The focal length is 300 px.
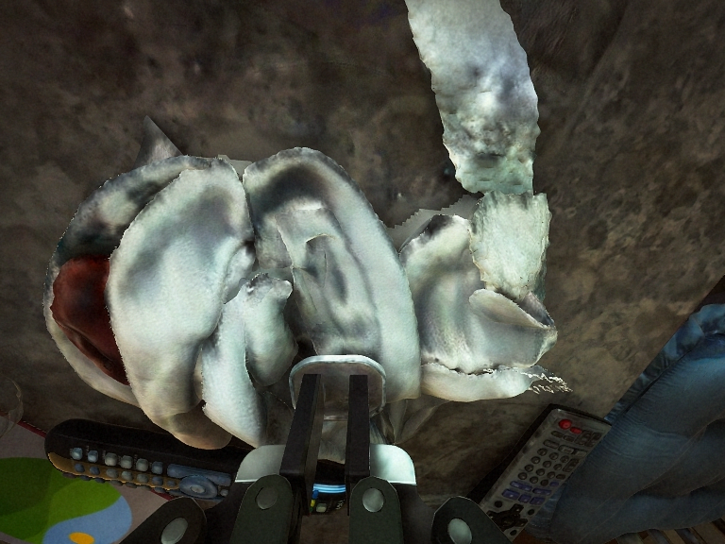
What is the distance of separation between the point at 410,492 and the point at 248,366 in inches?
3.04

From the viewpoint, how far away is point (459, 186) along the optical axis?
157 mm

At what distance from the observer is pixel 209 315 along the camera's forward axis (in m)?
0.116

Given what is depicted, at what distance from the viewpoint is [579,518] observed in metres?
0.462

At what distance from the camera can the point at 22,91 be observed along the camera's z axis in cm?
13.3

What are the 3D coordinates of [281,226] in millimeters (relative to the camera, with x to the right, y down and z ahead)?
(-33, -19, 121)

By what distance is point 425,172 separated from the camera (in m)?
0.154

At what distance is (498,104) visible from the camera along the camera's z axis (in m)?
0.134

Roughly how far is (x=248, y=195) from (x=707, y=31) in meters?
0.214

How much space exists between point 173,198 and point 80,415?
0.685 ft

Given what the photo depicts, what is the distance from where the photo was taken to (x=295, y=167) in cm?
11.2

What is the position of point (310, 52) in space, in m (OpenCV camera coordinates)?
(-0.023, -0.097, 0.131)

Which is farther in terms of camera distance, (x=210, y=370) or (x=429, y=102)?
(x=429, y=102)

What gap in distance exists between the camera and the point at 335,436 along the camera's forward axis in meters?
0.154

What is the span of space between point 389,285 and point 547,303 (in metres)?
0.124

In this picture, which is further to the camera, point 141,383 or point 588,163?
point 588,163

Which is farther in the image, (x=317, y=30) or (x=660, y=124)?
(x=660, y=124)
